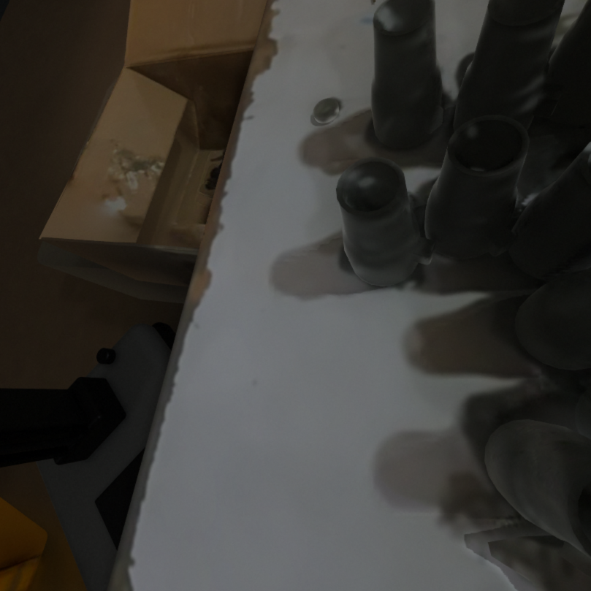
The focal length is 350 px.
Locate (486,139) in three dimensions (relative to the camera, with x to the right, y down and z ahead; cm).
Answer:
(4.9, -4.0, 9.4)

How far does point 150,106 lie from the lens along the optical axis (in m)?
0.56

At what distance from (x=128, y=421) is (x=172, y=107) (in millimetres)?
699

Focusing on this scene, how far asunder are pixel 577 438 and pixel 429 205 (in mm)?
70

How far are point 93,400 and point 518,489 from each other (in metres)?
0.89

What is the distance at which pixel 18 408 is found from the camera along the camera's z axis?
640mm

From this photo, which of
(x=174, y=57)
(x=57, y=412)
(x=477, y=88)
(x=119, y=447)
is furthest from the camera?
(x=119, y=447)

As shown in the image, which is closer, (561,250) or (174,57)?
(561,250)

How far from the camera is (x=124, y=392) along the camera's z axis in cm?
85.0

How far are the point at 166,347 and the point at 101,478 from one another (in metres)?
0.33

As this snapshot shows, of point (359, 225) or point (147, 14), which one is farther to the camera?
point (147, 14)

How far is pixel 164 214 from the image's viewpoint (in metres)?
0.73

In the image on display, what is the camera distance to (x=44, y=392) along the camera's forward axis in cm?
72.1

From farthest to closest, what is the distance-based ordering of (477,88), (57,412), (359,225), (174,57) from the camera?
(57,412) → (174,57) → (477,88) → (359,225)

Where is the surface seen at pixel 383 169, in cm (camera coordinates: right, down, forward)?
(2.2, -3.3, 9.2)

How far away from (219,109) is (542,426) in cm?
66.8

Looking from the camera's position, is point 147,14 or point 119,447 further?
point 119,447

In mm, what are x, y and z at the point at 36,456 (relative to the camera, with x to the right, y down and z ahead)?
(-530, 325, 682)

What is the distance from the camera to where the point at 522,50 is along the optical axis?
0.10 m

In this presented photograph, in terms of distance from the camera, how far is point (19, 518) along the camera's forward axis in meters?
1.05

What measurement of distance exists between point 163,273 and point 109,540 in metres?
0.63

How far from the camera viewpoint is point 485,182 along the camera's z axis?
8.7 cm

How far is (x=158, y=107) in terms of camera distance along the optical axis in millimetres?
562
